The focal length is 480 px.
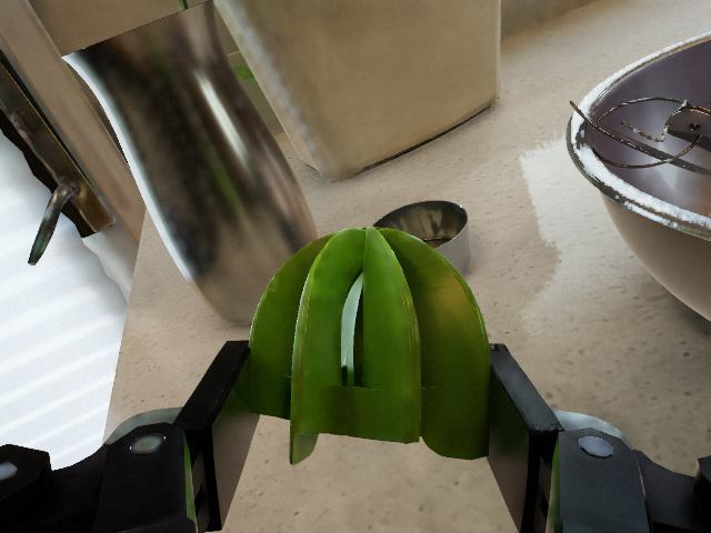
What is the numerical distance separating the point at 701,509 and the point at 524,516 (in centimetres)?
2.7

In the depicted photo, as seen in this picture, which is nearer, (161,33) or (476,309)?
(476,309)

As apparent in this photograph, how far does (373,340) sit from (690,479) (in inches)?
2.29

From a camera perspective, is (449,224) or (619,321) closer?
(619,321)

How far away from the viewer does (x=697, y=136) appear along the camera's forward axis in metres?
0.171

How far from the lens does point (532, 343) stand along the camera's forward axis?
204mm

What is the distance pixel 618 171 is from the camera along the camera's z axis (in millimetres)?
209

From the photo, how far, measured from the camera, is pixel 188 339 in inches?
11.42

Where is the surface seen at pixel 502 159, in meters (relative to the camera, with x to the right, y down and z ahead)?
(0.110, -0.080, 0.356)

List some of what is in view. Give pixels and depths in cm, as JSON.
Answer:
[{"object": "tall silver pitcher", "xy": [221, 158], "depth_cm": 23.0}]

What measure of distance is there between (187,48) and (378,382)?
0.184 metres

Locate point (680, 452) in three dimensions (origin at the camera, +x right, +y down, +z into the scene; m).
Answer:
(0.102, 0.059, 0.150)

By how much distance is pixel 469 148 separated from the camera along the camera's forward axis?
39.2cm

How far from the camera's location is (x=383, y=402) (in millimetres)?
95

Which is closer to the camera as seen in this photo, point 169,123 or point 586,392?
point 586,392

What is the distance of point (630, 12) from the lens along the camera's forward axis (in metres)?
0.567

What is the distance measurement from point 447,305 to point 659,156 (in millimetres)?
131

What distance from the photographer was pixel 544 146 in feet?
1.156
